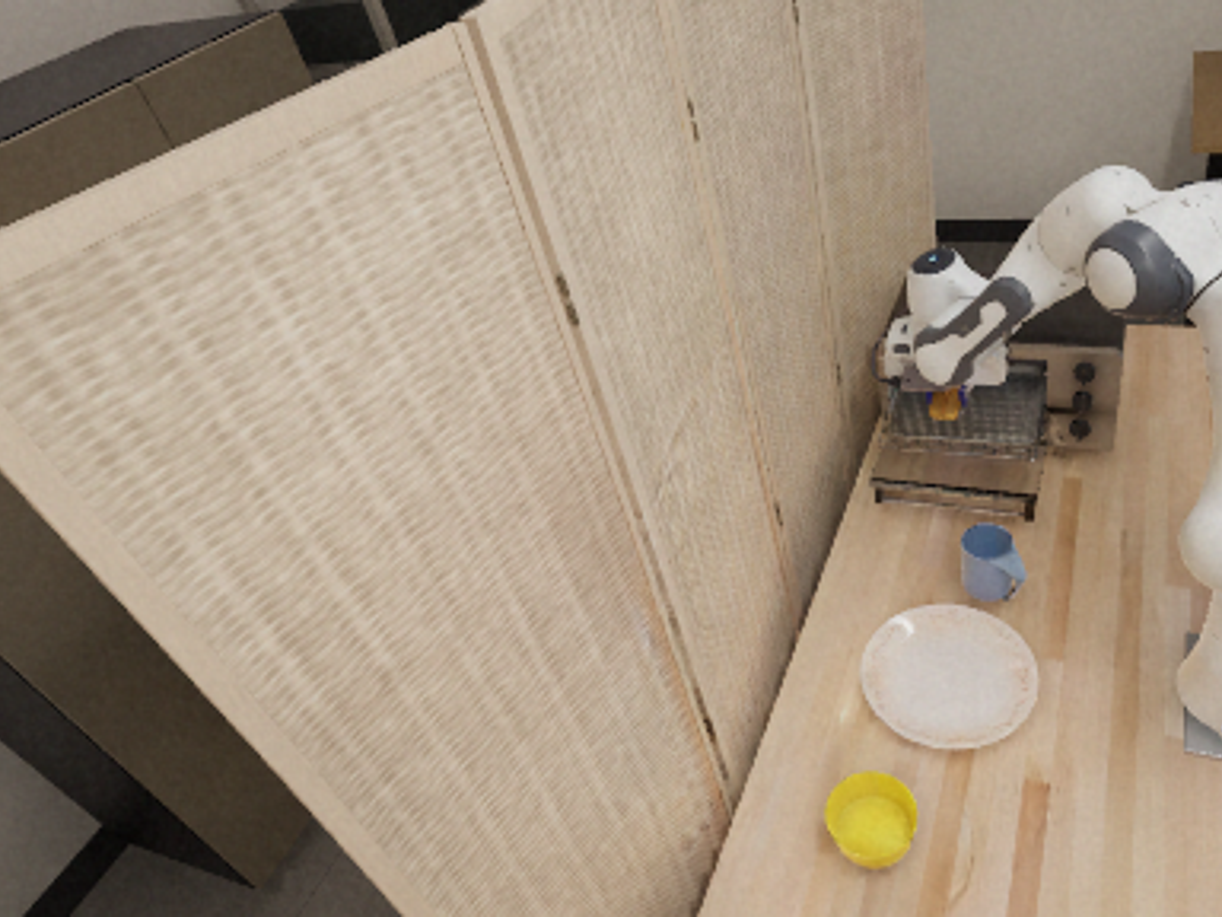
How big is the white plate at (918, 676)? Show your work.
True span ≈ 25.4 cm
Edges: (859, 676), (1036, 676)
Span in pixels = 1036 − 859 = 177 px
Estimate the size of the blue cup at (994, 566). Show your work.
True span ≈ 11.8 cm
Edges: (994, 526), (994, 601)
Span in pixels = 601 − 526 = 75 px
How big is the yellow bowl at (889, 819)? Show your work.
True span ≈ 12.2 cm
Edges: (838, 783), (906, 851)
Span in pixels = √((906 − 838)² + (851 − 783)²) = 96 px
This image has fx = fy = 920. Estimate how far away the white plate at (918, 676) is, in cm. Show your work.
Distance = focal length × true span / span in pixels = 920 × 25.4 / 177 = 132.0 cm
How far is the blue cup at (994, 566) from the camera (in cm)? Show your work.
Distance = focal length × true span / span in pixels = 920 × 11.8 / 75 = 144.7 cm
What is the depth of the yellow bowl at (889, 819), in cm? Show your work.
Distance = focal length × true span / span in pixels = 920 × 12.2 / 96 = 116.9 cm
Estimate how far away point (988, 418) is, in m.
1.637
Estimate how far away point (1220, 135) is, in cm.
263.1
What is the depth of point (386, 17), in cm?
230.7
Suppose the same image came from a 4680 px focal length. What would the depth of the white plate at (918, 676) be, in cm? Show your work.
Distance = focal length × true span / span in pixels = 4680 × 25.4 / 177 = 671.6 cm
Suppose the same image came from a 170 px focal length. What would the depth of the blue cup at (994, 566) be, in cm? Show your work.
Distance = focal length × true span / span in pixels = 170 × 11.8 / 75 = 26.7 cm
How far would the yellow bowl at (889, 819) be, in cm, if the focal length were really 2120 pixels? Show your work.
Distance = focal length × true span / span in pixels = 2120 × 12.2 / 96 = 269.4 cm
